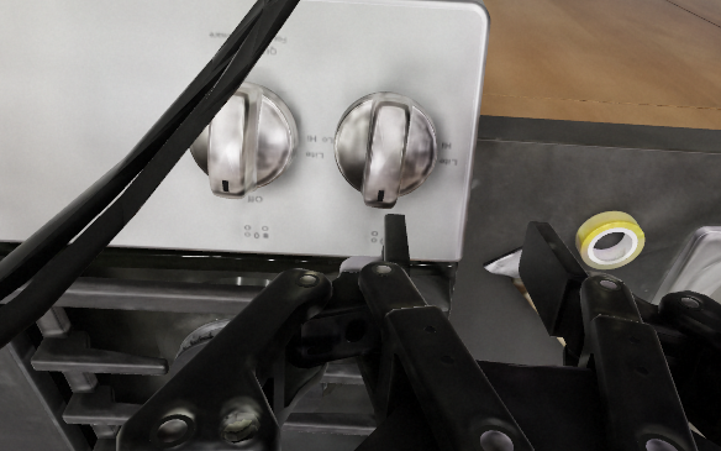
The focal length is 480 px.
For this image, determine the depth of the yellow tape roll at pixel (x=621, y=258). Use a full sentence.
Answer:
The yellow tape roll at pixel (x=621, y=258) appears at a camera distance of 34.7 cm.
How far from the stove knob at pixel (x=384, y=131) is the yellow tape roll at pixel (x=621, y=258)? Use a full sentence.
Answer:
Measured point to point, the yellow tape roll at pixel (x=621, y=258) and the stove knob at pixel (x=384, y=131) are 24.1 cm apart.
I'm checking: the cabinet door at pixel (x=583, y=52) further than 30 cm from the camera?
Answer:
Yes.
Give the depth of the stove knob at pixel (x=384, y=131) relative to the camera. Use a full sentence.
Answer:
In this image, the depth of the stove knob at pixel (x=384, y=131) is roughly 20.6 cm.
